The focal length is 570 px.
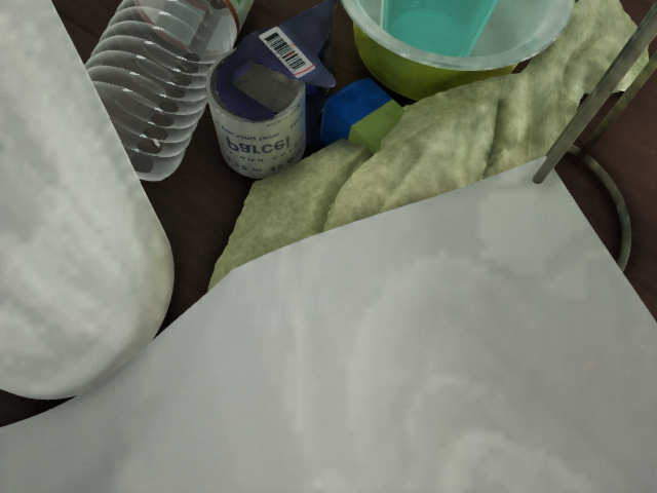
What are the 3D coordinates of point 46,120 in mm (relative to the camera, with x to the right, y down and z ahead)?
(-75, -33, 152)

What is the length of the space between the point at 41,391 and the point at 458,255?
194mm

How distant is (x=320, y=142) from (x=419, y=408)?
0.184m

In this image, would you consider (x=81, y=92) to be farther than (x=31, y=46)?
Yes

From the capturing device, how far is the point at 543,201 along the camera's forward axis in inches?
9.97

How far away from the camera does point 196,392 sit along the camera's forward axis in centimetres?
22.7

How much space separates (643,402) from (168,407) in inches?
7.12

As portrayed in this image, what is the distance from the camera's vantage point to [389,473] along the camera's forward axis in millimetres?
183

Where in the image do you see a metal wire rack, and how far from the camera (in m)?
(592,101), 0.206 m

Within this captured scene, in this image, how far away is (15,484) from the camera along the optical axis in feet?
0.797

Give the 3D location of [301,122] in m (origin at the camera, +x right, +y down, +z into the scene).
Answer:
(-0.014, -0.065, 0.302)

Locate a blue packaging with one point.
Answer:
(296, 67)

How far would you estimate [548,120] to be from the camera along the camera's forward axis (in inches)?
12.65

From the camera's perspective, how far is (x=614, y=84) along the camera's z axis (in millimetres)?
195

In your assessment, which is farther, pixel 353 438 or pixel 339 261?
pixel 339 261

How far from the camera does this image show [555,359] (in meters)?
0.218

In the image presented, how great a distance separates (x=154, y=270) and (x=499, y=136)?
194 mm

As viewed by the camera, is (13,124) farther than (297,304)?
No

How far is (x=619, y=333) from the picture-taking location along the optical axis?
8.75 inches
